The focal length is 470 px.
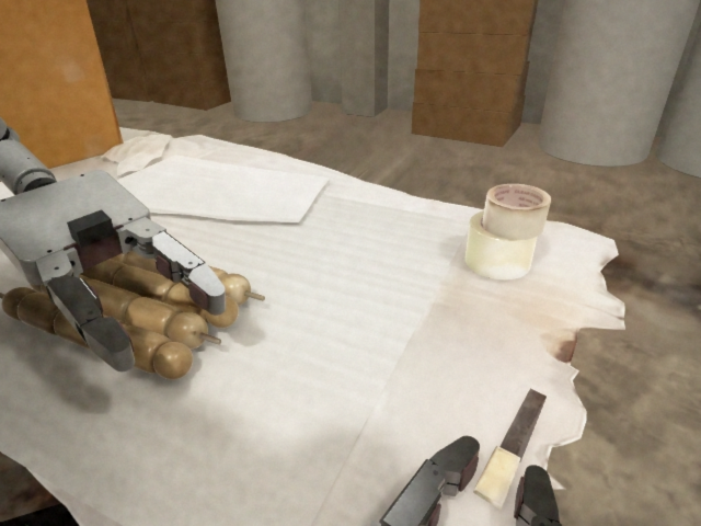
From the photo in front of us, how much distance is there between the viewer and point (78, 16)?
1105 millimetres

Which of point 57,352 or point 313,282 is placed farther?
point 313,282

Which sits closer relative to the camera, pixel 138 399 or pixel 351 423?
pixel 351 423

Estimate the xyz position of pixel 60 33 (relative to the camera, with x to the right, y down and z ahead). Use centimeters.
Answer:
(-67.3, -53.3, 109.2)

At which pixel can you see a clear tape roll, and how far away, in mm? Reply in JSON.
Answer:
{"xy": [513, 207], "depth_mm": 679}

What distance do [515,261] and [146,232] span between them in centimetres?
52.4

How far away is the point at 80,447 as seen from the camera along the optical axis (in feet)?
1.651

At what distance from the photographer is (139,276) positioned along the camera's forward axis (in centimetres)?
68.6

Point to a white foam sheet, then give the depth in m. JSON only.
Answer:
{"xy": [217, 185], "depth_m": 1.048}

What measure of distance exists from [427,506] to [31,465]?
16.02 inches

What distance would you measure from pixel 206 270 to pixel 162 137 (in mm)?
921

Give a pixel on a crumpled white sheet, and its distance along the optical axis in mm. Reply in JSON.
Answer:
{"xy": [145, 149], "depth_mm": 1222}

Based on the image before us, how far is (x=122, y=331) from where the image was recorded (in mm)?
469

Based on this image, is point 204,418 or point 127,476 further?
point 204,418

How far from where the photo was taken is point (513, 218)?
68.3 cm

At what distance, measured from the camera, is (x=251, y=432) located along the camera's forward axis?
51.4cm

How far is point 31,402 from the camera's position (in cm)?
55.6

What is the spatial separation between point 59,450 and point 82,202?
0.294 m

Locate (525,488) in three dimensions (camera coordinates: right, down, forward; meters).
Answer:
(0.153, 0.197, 0.411)

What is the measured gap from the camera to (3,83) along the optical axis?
1051mm
